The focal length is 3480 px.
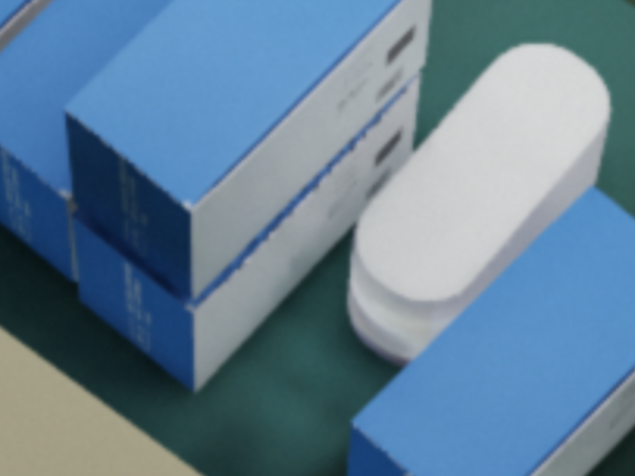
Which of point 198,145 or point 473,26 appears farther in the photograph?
point 473,26

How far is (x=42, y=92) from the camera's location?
5.872ft

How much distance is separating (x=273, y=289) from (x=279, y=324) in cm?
3.1

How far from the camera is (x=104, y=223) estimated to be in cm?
175.3

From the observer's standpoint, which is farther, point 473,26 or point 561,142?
point 473,26

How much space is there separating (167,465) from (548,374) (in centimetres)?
37.0

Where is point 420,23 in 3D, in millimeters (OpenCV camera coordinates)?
(52, -107, 1747)

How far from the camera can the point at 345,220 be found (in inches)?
73.34

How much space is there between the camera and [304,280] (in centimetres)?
186.8

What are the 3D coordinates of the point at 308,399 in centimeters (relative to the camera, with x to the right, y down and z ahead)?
(-0.5, 8.5, 183.9)

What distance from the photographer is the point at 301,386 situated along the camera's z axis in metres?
1.842

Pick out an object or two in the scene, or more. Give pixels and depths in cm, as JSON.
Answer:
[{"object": "blue box", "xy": [467, 427], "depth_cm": 171.8}]

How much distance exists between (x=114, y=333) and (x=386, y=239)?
16.8cm

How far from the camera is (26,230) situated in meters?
1.853

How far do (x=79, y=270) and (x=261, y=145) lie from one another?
0.641 feet

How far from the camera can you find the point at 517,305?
1.747m

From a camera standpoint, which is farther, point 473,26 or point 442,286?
point 473,26

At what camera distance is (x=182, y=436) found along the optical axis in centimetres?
182.9
